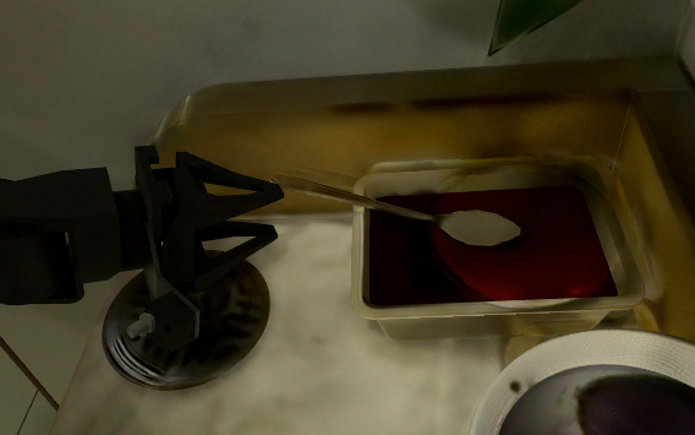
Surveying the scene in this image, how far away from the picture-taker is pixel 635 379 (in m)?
0.273

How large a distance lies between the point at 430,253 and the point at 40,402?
1386 millimetres

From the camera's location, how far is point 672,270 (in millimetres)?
382

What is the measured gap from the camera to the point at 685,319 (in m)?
0.364

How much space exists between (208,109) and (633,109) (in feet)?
1.024

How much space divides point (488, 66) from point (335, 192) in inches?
5.99

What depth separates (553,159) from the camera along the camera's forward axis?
49.5 centimetres

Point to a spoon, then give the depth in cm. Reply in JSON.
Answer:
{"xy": [487, 224], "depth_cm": 45.9}

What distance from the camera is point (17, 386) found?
154.2 centimetres

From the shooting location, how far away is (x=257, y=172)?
523 millimetres

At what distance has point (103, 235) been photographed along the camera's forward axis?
400 mm

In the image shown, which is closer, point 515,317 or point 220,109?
point 515,317

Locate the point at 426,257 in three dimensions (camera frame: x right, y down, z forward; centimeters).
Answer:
(5.6, 2.9, 45.0)

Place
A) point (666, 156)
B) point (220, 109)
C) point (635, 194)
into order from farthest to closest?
point (220, 109) > point (635, 194) > point (666, 156)

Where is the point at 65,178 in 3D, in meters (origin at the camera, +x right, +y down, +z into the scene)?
(-0.187, -0.026, 0.414)

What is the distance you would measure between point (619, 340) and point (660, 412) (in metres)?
0.047

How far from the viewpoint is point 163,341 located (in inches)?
14.77
